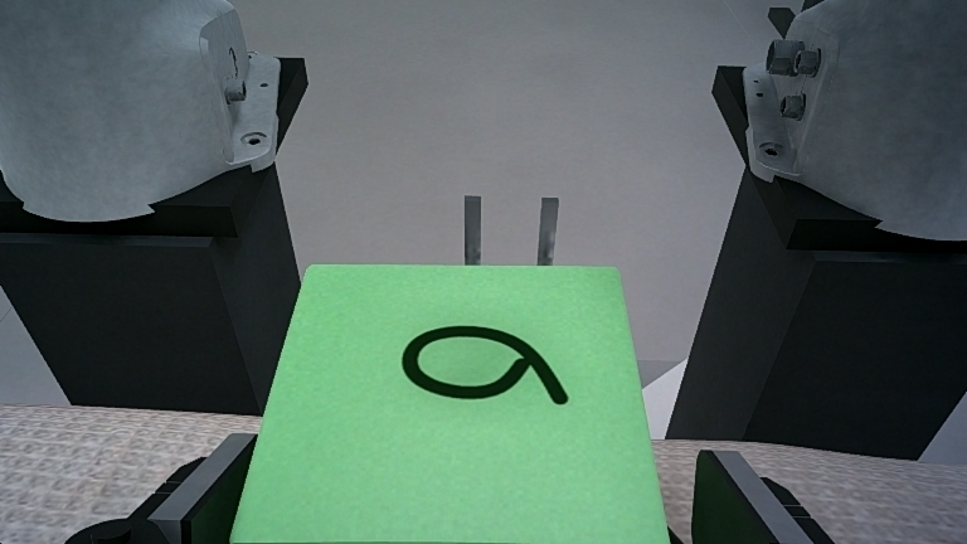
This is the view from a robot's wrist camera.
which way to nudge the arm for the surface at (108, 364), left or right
left

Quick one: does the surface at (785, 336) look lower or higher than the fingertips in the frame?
higher

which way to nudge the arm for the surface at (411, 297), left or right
left

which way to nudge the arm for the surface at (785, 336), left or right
right

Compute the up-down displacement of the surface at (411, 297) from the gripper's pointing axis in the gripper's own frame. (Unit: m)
0.036 m up

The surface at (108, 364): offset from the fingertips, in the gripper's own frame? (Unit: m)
0.268 m left, 0.076 m down, 0.330 m forward

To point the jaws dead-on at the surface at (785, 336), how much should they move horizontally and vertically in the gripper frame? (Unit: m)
0.189 m right, 0.049 m down

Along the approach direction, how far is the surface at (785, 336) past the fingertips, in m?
0.311 m

